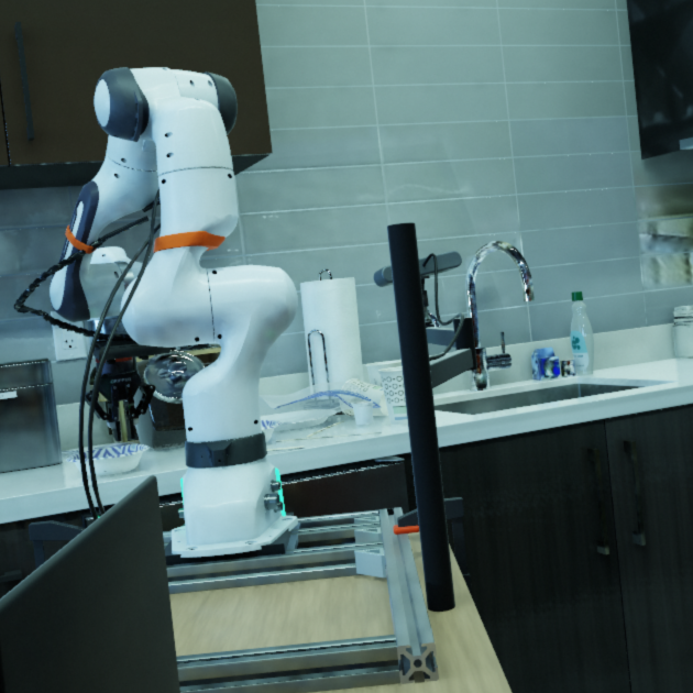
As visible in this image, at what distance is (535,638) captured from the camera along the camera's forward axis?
6.839 feet

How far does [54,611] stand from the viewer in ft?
1.610

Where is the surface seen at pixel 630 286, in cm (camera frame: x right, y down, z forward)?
(83.5, -17.6, 292.6)

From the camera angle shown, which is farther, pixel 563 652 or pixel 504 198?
pixel 504 198

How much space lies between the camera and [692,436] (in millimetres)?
2245

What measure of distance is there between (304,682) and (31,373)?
126.6cm

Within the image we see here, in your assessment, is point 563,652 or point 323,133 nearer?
point 563,652

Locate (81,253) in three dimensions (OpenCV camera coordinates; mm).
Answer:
(-441, -155, 1660)

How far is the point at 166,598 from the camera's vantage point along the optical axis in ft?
2.465

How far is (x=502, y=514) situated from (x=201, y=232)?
3.201ft

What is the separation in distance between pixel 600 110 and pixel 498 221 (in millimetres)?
480

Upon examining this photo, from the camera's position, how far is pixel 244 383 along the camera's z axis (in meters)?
1.431

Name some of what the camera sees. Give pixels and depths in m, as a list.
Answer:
- bowl (124, 459): 1.807 m
- dish soap bottle (581, 332): 2.722 m

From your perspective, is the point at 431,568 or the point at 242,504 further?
the point at 242,504

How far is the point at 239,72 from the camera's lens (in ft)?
6.995

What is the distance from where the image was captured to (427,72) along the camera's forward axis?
2.675 meters

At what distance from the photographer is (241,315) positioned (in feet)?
4.656

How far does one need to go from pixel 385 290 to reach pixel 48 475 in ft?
3.496
